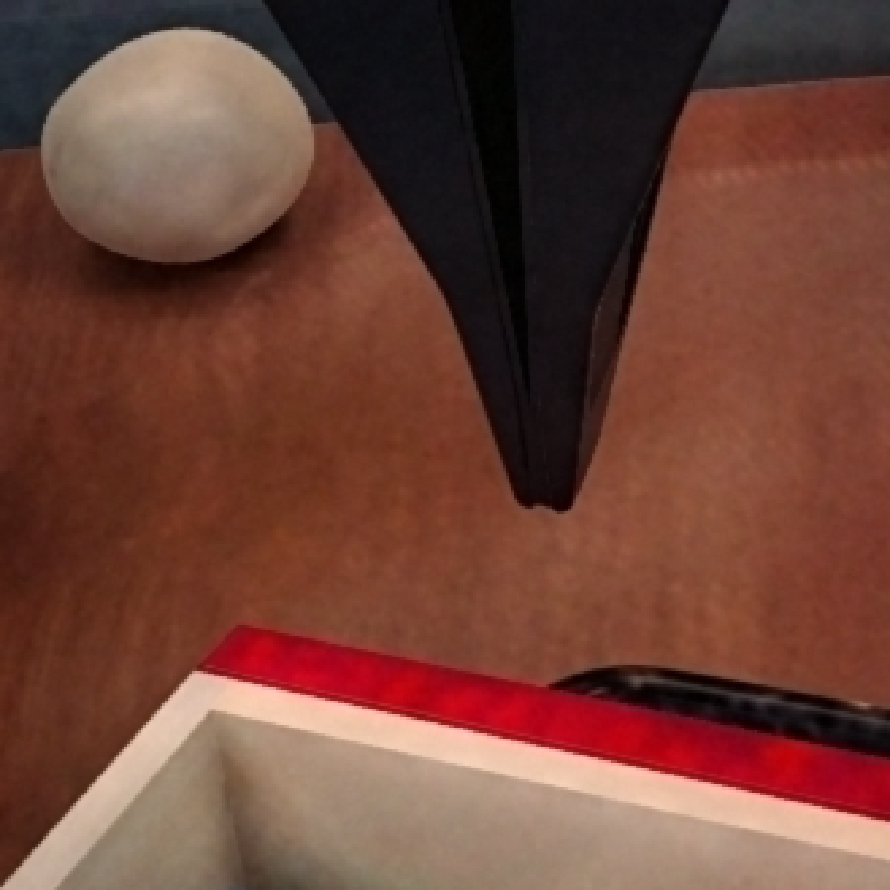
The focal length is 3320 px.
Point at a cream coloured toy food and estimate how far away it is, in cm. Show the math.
Pixel: (133, 125)
Opposite edges: (67, 221), (286, 75)
Span in pixels = sqrt((286 - 67)^2 + (221 - 75)^2) = 263 px
True span ≈ 4.9 cm
Depth = focal length * true span / span in pixels = 3320 * 4.9 / 263 = 61.9 cm
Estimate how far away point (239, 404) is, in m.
0.568
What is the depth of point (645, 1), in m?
0.307
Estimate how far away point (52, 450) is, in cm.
56.1
